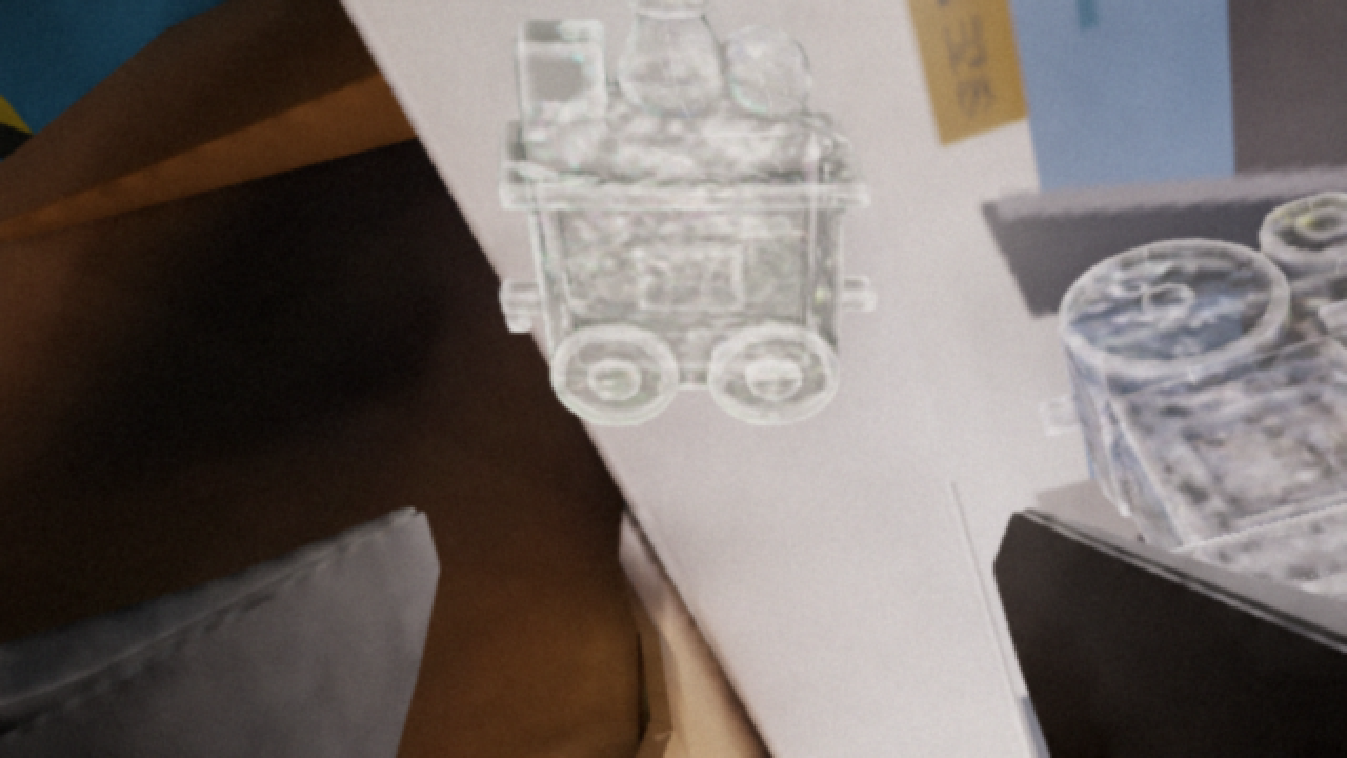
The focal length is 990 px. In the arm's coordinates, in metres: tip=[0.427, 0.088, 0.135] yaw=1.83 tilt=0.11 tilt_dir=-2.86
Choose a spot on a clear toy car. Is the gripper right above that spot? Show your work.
Clear toy car: at (727, 156)
Where the gripper would land: (706, 287)
Gap right in the image ≈ 0.004 m
Gap up in the image ≈ 0.022 m
Image right, in the arm's axes = (cos(yaw), sin(yaw)) = (cos(1.83), sin(1.83)) = (-0.256, 0.967)
Image up, in the arm's axes = (-sin(yaw), cos(yaw)) = (-0.967, -0.256)
Move = gap right × image right + gap up × image up = 0.004 × (-0.256, 0.967) + 0.022 × (-0.967, -0.256) = (-0.022, -0.002) m
New position = tip + move = (0.427, 0.088) + (-0.022, -0.002) = (0.405, 0.086) m
Length of the move = √((-0.022)² + (-0.002)²) = 0.022 m
Lined up (within 0.02 m)? 0.022 ≥ 0.02, so no
